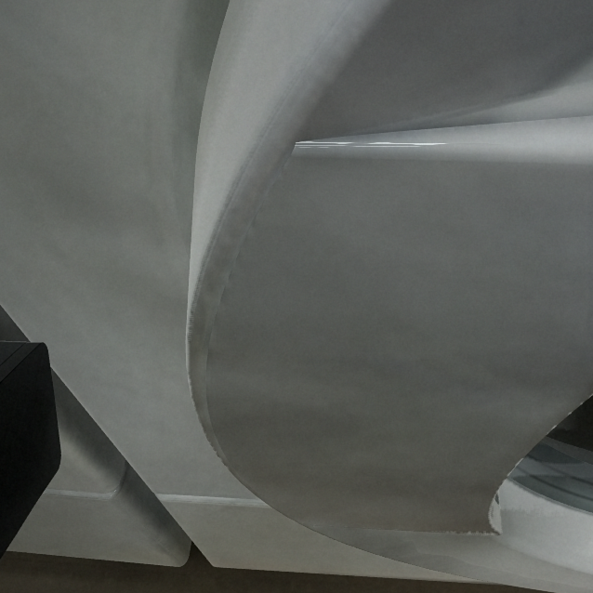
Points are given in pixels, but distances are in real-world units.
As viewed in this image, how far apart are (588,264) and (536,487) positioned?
21.3cm

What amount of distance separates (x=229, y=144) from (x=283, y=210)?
13mm

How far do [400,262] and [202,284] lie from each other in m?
0.029

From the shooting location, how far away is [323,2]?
60 mm

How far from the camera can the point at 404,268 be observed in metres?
0.085

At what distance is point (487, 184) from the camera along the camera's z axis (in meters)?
0.072

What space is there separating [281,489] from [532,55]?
0.142 metres

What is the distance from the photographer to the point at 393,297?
9.1 centimetres

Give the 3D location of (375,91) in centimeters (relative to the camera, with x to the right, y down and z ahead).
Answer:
(0.8, -2.0, 6.3)

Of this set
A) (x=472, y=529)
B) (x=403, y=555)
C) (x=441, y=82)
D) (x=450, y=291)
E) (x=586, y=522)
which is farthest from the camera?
(x=586, y=522)

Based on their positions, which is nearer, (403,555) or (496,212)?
(496,212)

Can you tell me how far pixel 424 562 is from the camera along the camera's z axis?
10.55 inches

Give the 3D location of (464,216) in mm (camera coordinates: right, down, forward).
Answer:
(20, -9, 76)

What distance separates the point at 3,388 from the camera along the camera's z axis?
82 mm

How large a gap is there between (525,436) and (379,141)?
0.077 metres

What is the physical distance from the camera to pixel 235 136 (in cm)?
8.0

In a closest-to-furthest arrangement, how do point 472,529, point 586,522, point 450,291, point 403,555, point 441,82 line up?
point 441,82 → point 450,291 → point 472,529 → point 403,555 → point 586,522

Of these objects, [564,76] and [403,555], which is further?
[403,555]

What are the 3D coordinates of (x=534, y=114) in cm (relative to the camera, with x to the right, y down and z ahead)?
(2.5, -1.9, 6.8)

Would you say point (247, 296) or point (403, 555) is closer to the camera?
point (247, 296)

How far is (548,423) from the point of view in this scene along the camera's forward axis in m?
0.117

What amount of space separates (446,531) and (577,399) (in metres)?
0.119

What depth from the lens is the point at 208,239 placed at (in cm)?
8.9
